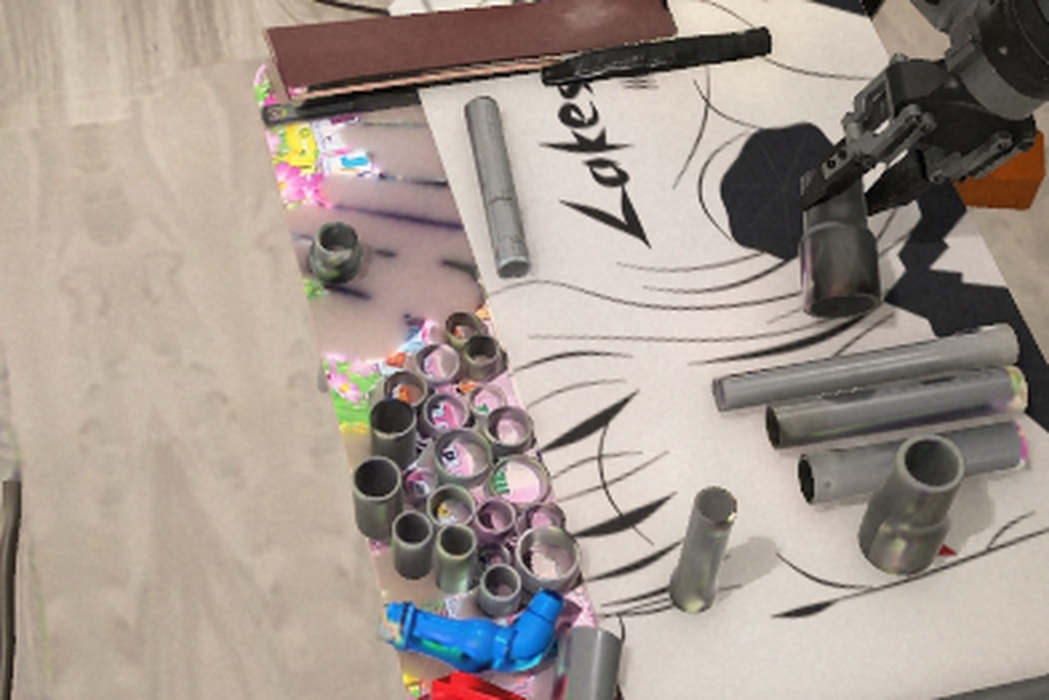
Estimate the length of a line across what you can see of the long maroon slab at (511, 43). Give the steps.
Actual size ≈ 25.9 cm
Edges: (275, 67), (677, 27)
Apparent size = √((677 − 275)² + (67 − 27)²) = 404 px
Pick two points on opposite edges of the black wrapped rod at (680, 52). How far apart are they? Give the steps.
Actual size ≈ 15.0 cm
Edges: (539, 73), (771, 40)
Apparent size = √((771 − 539)² + (73 − 40)²) = 234 px
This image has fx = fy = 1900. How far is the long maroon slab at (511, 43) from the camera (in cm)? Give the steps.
Distance from the camera = focal length × actual size / apparent size = 1900 × 25.9 / 404 = 121.8 cm
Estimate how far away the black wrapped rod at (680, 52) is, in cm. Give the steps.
Distance from the camera = focal length × actual size / apparent size = 1900 × 15.0 / 234 = 121.8 cm
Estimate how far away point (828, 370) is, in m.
1.063
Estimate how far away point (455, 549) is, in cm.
101.2
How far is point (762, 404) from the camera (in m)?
1.067
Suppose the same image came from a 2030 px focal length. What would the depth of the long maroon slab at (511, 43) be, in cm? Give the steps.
Distance from the camera = focal length × actual size / apparent size = 2030 × 25.9 / 404 = 130.1 cm
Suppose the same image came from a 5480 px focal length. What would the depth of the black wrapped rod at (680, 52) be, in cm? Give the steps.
Distance from the camera = focal length × actual size / apparent size = 5480 × 15.0 / 234 = 351.3 cm
